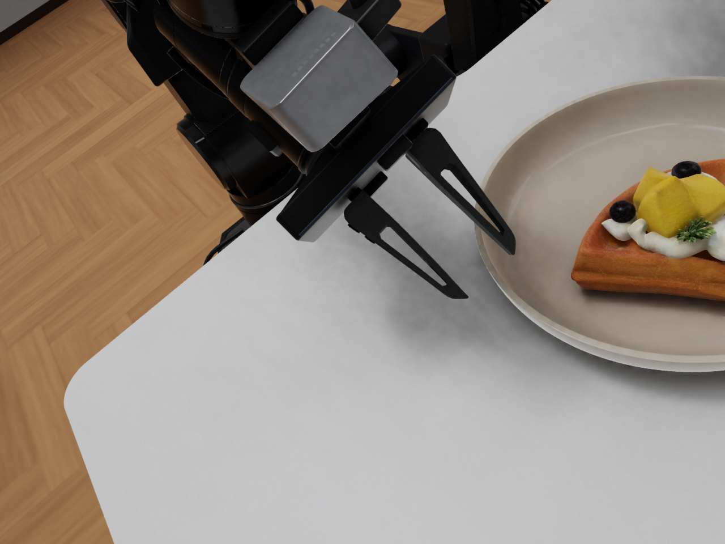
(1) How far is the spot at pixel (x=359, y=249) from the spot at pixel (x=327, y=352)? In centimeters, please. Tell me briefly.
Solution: Somewhere around 8.7 cm.
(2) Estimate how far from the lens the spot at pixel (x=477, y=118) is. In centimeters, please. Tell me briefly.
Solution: Around 44.3 cm.
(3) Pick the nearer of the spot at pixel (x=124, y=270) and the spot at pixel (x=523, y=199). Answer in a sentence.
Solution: The spot at pixel (x=523, y=199) is in front.
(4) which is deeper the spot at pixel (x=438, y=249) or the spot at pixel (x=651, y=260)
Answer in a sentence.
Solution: The spot at pixel (x=438, y=249) sits farther back.
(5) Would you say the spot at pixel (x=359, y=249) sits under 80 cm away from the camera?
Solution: yes
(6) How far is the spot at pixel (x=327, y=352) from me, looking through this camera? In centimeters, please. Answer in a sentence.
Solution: I'd estimate 35.2 cm.
